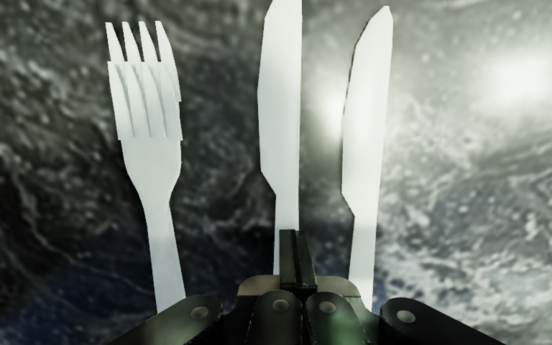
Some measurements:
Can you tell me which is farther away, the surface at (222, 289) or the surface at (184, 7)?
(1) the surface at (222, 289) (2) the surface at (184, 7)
1
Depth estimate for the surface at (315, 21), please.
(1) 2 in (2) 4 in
2
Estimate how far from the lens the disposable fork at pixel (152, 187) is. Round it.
4 in.
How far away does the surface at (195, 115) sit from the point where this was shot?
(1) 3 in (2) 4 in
2
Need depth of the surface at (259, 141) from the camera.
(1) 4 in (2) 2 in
1
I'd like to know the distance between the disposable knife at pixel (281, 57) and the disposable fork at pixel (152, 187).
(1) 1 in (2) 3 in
2
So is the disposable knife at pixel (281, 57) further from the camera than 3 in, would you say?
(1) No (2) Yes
2
